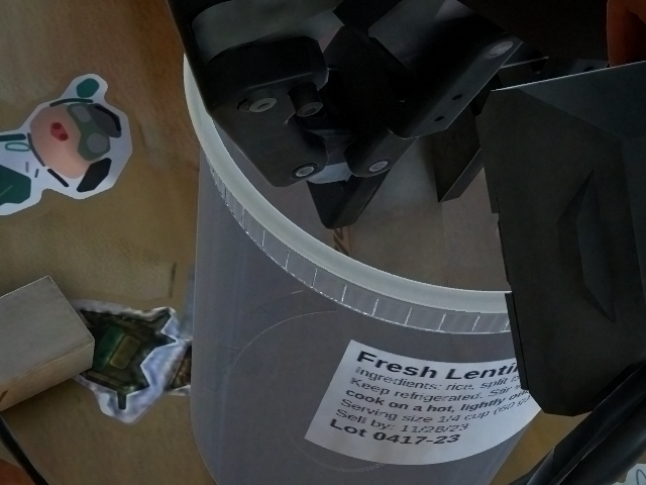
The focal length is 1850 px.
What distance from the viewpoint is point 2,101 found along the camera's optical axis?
552mm

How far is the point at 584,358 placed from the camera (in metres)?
0.244

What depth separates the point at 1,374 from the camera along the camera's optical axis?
0.480m

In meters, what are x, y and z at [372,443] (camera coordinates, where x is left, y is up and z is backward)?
(-0.011, -0.046, -0.423)

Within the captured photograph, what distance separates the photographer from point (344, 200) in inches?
16.52

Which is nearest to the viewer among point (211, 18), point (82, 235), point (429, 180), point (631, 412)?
point (631, 412)

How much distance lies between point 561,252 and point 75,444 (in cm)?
26.9

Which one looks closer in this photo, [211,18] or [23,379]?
[211,18]

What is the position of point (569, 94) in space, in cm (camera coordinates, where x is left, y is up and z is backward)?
(-3.2, 1.9, -24.2)

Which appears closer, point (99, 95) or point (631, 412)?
point (631, 412)

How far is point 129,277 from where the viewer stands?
52.2 cm

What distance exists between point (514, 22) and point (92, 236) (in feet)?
0.795

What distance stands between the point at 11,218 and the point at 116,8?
0.089m

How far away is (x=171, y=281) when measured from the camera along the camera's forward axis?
524 mm

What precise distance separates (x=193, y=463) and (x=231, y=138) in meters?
0.158

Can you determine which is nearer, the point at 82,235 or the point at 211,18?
the point at 211,18

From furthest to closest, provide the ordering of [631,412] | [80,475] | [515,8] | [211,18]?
[80,475] → [211,18] → [515,8] → [631,412]

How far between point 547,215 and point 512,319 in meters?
0.020

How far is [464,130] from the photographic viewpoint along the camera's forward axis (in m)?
0.421

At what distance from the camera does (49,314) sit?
493 millimetres

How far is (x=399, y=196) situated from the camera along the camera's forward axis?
0.440 metres

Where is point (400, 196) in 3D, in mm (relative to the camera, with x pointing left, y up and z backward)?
(-18, 11, -440)
